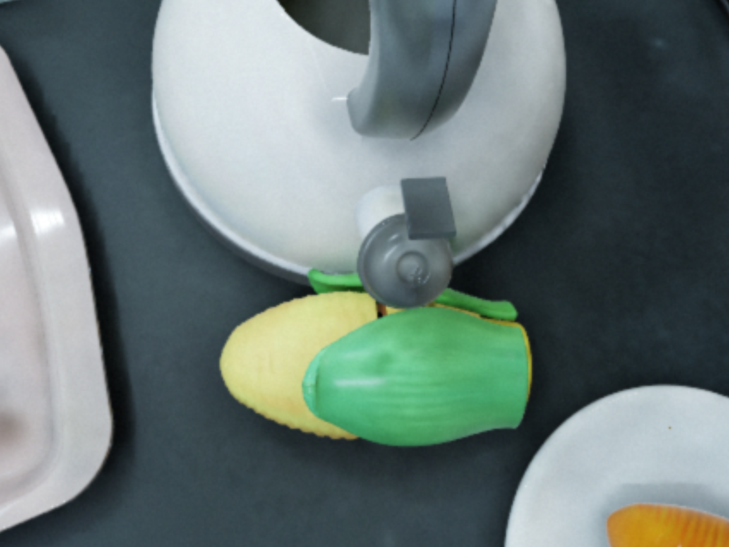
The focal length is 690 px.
- Which lies at the greater depth: the spot at <450, 498> or the spot at <626, 160>?
= spot at <626, 160>
- The spot at <139, 324> to the spot at <30, 246>, how far, in cm? Roughly is fine. Just the number.
= 4
- Which sits in front relative to the camera, the spot at <206, 129> or the spot at <30, 246>?
= spot at <206, 129>
